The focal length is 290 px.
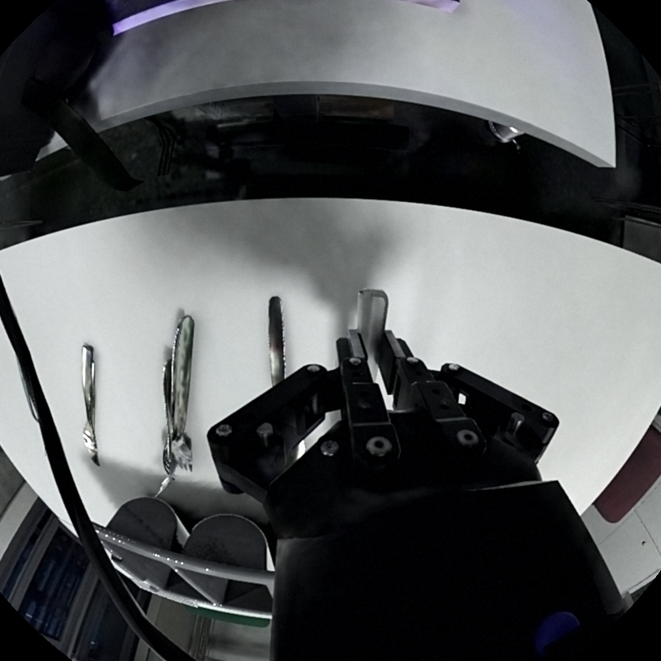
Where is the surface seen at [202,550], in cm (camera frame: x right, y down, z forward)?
(-15.4, 27.1, 25.7)

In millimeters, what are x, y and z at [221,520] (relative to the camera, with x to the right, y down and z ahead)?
(-142, 252, 306)

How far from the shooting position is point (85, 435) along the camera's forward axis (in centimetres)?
26.3

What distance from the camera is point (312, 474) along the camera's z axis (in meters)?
0.07

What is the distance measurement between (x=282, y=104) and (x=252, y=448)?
52.4 centimetres

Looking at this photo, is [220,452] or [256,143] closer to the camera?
[220,452]

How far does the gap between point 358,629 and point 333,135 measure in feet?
2.80

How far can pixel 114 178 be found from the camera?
0.529ft

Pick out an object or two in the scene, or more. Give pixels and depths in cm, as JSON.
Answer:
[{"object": "grey cutlery holder", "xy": [237, 573], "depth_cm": 21.8}, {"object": "silver fork", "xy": [166, 401], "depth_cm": 21.2}, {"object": "black box", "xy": [92, 152], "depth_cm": 12.4}]

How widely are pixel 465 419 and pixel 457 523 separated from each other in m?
0.05

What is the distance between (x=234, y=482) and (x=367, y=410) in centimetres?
4.9

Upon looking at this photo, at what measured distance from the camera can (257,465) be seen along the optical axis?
7.9cm

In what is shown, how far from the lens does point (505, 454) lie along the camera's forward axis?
0.07 meters

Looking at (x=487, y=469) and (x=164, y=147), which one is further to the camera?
(x=164, y=147)

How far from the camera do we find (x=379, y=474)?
0.215ft

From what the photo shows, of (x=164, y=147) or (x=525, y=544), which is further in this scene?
(x=164, y=147)

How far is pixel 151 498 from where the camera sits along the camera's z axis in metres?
0.31

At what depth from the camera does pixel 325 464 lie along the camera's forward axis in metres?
0.07
